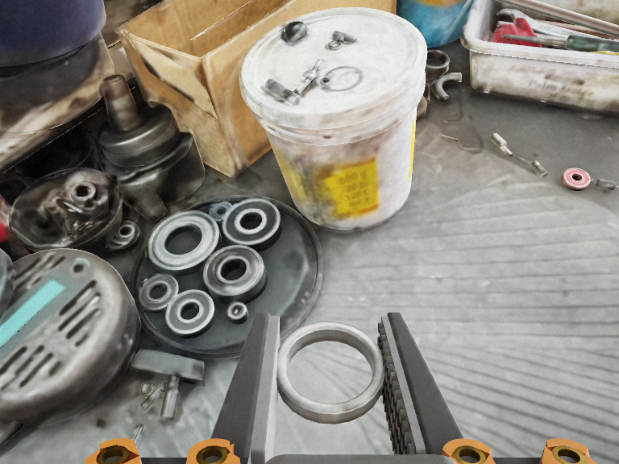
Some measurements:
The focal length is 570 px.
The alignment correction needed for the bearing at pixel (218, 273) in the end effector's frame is 0.06 m left and 0.05 m down.
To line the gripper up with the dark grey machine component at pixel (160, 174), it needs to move 0.11 m left.
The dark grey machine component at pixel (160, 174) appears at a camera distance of 0.40 m.
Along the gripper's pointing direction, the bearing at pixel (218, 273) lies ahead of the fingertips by 0.18 m.
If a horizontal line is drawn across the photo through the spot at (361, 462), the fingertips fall above it.
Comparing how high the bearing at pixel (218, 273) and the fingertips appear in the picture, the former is higher.
